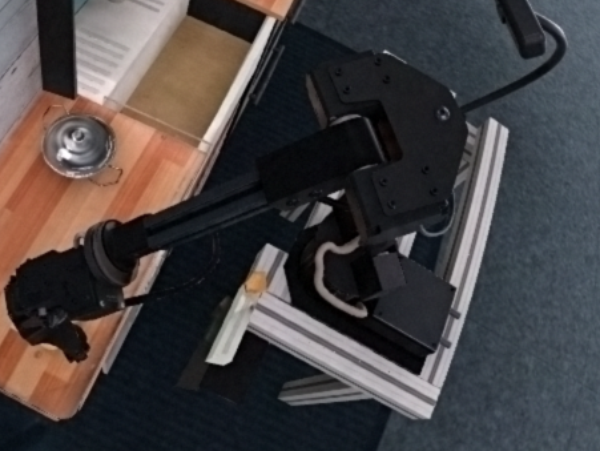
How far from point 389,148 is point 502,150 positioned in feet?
1.930

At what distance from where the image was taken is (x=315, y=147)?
0.956 ft

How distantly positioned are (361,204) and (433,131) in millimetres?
58

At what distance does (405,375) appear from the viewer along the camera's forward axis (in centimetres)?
63.0

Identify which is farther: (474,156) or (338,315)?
(474,156)

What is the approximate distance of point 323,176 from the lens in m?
0.288

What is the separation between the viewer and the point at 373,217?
0.268m

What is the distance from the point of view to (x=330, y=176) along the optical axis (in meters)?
0.286

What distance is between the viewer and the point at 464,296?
698 mm

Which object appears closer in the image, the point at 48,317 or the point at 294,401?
the point at 48,317

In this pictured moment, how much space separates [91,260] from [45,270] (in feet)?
0.164

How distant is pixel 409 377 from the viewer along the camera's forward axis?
63.1 centimetres

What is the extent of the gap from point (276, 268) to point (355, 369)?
15.3cm

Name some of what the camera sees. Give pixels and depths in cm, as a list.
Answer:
- silver pot lid (71, 136): 59.2 cm

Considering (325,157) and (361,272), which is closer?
(325,157)

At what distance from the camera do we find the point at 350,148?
28.5 cm

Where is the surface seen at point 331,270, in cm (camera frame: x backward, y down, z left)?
(-55.1, 4.6, -3.4)

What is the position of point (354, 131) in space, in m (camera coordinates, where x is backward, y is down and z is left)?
(-0.286, -0.050, -0.031)
